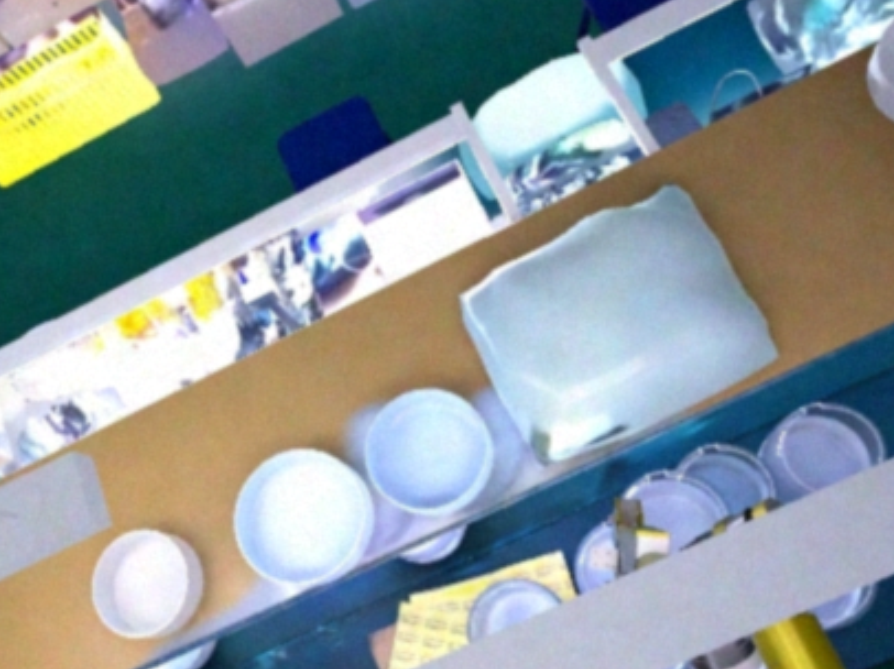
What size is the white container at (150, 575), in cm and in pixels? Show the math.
Physical size ~ 17.4 cm
Endpoints: (92, 584), (202, 584)
Size in pixels = 202 - 92 = 110 px
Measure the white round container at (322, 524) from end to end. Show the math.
Physical size ~ 20.9 cm
Endpoints: (242, 488), (365, 550)
Size in pixels = sqrt((365 - 242)**2 + (550 - 488)**2) = 138 px
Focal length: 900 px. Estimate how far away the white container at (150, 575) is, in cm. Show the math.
Distance from the camera = focal length * physical size / size in pixels = 900 * 17.4 / 110 = 142.4 cm
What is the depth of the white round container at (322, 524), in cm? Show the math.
Distance from the camera = focal length * physical size / size in pixels = 900 * 20.9 / 138 = 136.3 cm
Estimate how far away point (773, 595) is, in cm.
64.0
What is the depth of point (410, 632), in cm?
174.1
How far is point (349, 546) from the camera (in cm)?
137.1
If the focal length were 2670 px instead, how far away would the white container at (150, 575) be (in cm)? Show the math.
Distance from the camera = focal length * physical size / size in pixels = 2670 * 17.4 / 110 = 422.3 cm
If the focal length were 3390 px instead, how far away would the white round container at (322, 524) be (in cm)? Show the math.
Distance from the camera = focal length * physical size / size in pixels = 3390 * 20.9 / 138 = 513.4 cm
